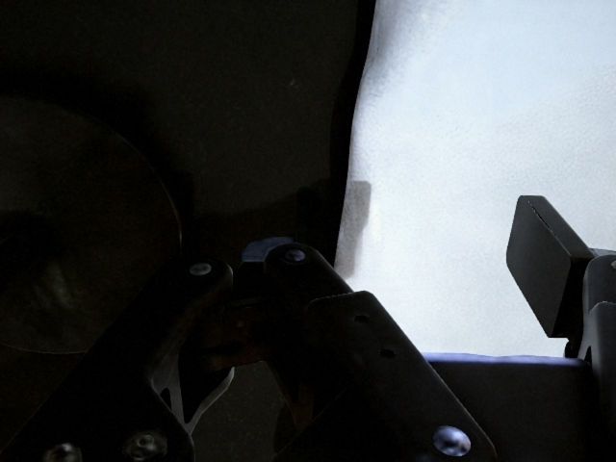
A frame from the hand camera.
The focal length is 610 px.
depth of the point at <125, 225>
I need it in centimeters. Maybe 24.1 cm.
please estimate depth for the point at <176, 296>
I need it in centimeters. The depth is 10.9 cm.
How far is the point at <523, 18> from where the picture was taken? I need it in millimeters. That's 202 mm.
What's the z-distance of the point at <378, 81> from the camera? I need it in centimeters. Its depth is about 21.5 cm.
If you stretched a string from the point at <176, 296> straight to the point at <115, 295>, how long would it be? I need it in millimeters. Approximately 160 mm.
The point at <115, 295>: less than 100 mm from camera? no
